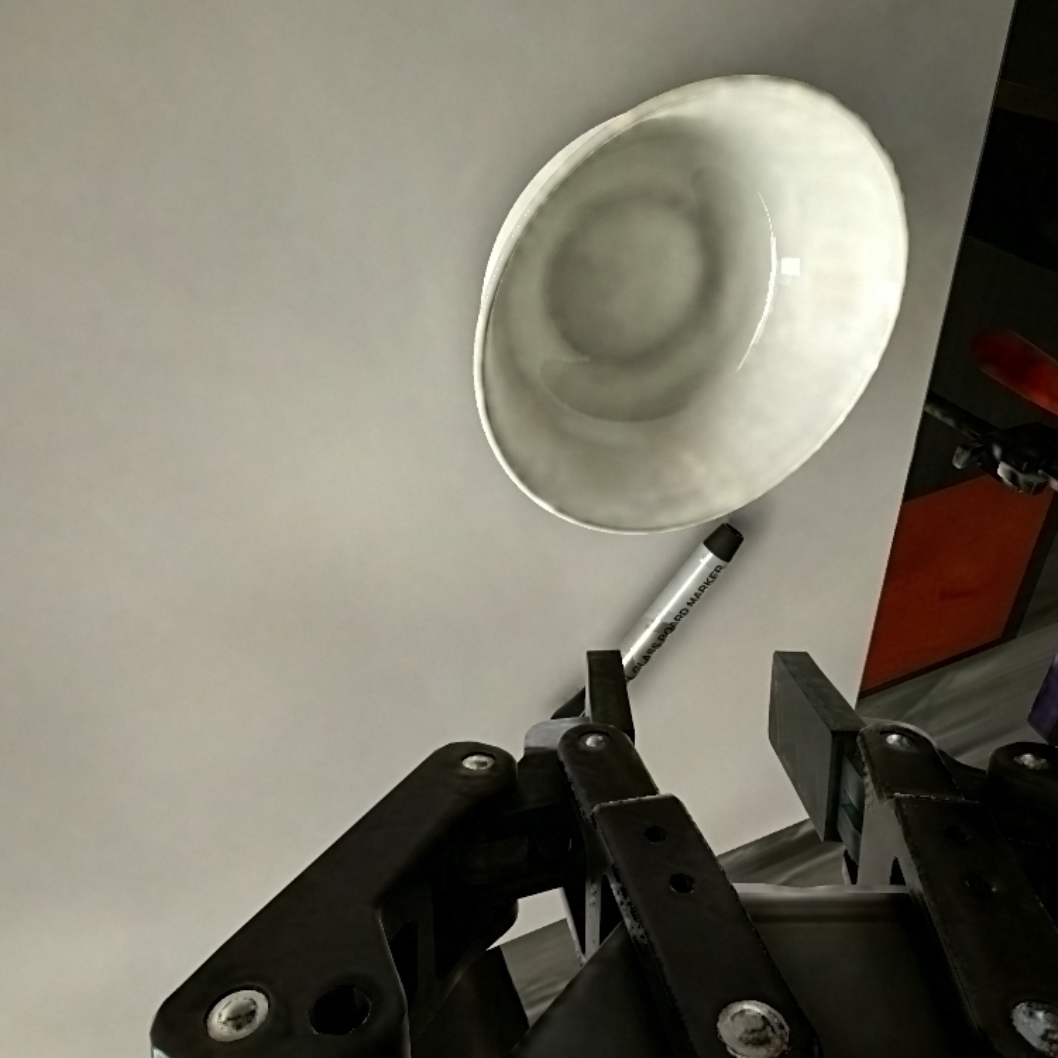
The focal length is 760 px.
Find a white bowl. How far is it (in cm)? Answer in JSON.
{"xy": [742, 329], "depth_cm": 25.7}
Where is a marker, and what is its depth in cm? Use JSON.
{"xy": [672, 603], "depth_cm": 34.2}
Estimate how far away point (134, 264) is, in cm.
20.7
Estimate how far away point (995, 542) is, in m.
1.75
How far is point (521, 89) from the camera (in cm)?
21.4
